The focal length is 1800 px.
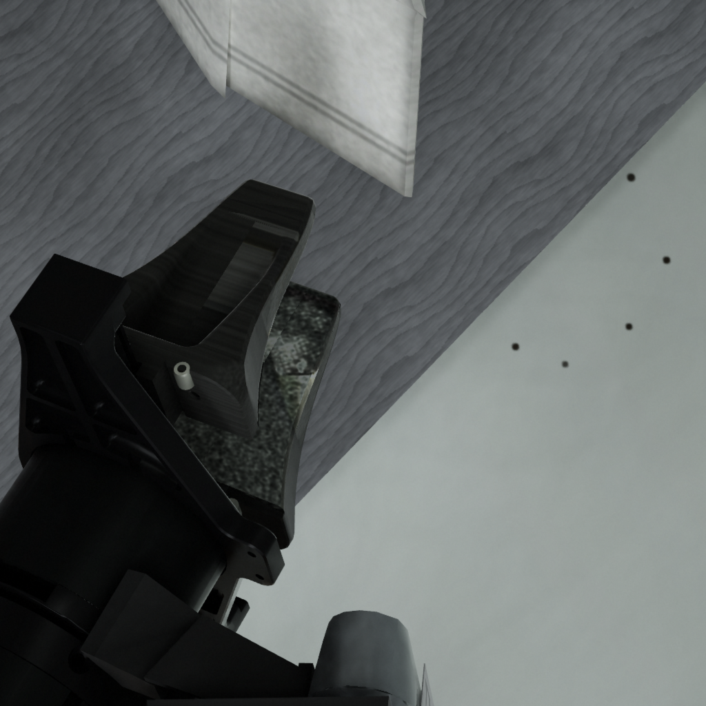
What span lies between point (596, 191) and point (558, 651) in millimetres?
186

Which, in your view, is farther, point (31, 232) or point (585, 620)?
point (585, 620)

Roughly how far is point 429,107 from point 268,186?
16.6 cm

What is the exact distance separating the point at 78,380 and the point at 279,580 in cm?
30.2

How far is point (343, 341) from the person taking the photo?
0.631 meters

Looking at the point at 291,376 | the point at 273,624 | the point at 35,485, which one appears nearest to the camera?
the point at 35,485

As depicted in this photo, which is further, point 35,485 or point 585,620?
point 585,620

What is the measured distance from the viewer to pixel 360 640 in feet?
1.372

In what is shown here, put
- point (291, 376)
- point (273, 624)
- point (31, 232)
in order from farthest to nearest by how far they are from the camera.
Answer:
point (273, 624)
point (31, 232)
point (291, 376)

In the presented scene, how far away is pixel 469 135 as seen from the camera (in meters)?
0.637

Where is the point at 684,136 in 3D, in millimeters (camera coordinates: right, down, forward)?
(132, -87, 717)

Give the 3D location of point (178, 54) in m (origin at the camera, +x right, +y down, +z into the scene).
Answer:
(-0.062, -0.106, 0.635)

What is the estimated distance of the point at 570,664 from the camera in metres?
0.702

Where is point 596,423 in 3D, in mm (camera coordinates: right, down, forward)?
(96, 28, 709)

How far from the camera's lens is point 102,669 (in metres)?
0.420

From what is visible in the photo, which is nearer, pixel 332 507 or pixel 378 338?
pixel 378 338

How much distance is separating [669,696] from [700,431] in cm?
10.5

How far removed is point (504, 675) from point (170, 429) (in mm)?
316

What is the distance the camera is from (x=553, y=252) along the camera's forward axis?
28.05 inches

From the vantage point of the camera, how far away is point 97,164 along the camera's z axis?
0.632 metres

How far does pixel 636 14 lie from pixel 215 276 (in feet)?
0.799

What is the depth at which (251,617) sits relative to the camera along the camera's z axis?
2.295 ft

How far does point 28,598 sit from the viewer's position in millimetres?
419
